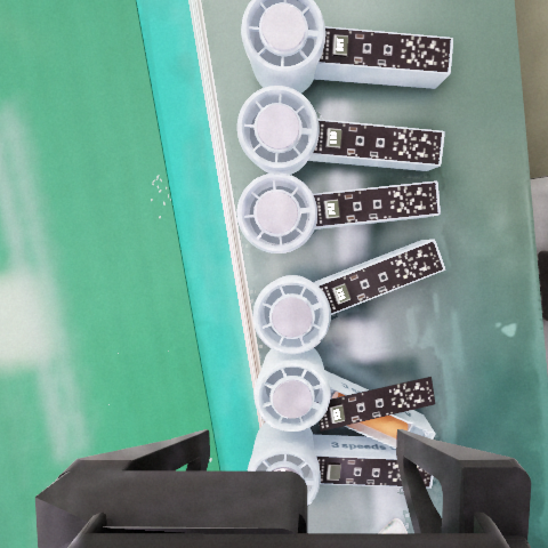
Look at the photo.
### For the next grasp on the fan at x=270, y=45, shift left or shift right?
Left, I think.

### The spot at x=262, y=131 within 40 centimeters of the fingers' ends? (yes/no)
yes

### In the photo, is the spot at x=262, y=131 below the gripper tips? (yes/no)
No.

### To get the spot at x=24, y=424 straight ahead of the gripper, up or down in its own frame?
The gripper should go down.

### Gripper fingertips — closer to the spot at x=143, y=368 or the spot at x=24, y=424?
The closer one is the spot at x=143, y=368.

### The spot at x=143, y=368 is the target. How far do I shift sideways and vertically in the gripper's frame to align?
It's 15.3 centimeters to the left and 2.6 centimeters down in the gripper's frame.

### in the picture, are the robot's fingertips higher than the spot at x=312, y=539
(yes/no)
Yes.

